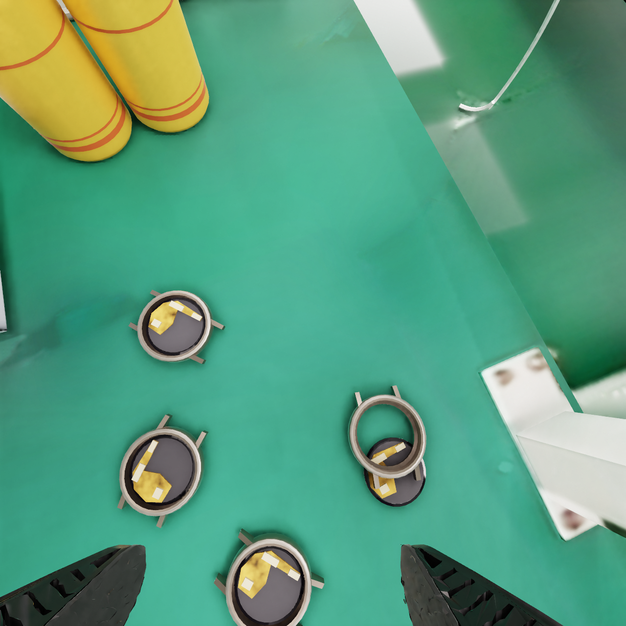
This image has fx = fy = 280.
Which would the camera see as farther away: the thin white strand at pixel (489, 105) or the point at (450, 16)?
point at (450, 16)

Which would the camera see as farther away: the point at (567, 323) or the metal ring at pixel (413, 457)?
point at (567, 323)

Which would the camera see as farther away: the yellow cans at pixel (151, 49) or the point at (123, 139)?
point at (123, 139)

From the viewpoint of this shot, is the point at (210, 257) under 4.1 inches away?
No.

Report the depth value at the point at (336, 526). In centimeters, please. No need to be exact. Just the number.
16

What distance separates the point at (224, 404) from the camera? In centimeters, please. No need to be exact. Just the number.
17

